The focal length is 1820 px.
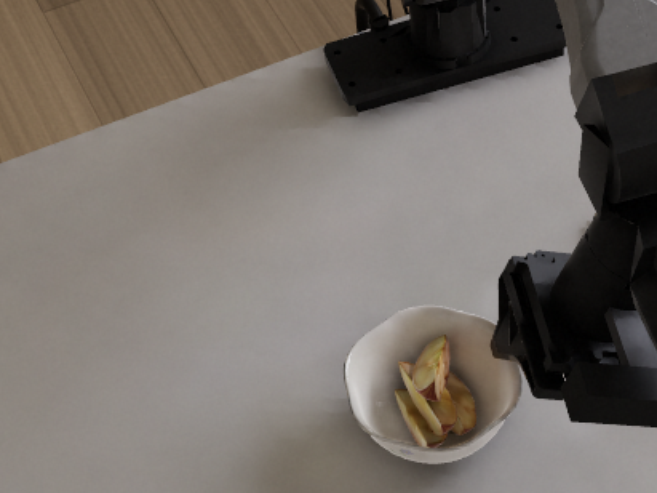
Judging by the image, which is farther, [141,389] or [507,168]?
[507,168]

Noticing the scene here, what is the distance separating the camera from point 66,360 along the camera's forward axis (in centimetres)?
134.1

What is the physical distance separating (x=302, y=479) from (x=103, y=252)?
0.885 feet

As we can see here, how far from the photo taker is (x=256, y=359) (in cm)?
132.7

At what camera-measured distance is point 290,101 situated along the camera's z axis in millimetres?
1502

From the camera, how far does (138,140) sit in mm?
1487

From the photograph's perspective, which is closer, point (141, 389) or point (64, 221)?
point (141, 389)

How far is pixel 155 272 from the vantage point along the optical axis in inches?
54.75

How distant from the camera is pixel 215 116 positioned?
4.915ft

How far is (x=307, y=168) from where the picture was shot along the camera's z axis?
57.07 inches

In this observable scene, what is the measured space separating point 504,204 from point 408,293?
0.11 m

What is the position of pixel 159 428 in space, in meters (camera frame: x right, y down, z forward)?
(-0.120, 0.129, 1.294)

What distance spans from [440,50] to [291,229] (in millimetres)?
198

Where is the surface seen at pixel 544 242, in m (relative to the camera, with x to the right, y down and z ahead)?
(0.163, -0.003, 1.377)

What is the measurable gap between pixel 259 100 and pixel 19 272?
25.1 centimetres

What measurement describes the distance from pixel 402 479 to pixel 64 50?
61.25 inches

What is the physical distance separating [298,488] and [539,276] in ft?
0.78

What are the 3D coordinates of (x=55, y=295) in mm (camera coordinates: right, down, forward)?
(-207, 37, 1384)

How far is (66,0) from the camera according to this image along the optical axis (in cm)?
274.6

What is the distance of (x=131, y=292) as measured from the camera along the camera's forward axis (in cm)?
138.0
